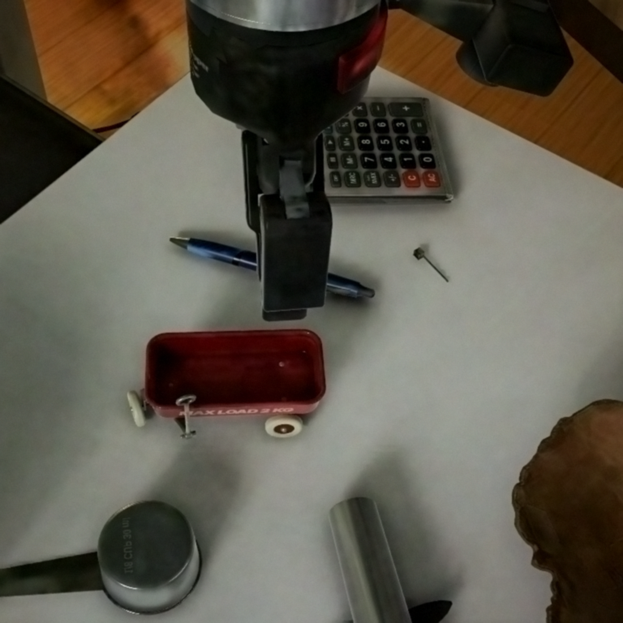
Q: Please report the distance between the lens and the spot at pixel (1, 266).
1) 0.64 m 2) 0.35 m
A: 1
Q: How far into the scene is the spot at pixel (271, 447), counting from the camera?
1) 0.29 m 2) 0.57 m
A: 2
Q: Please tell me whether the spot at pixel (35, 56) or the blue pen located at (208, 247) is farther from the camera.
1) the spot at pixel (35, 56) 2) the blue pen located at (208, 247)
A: 1
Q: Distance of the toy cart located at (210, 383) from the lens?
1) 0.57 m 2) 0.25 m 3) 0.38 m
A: 1
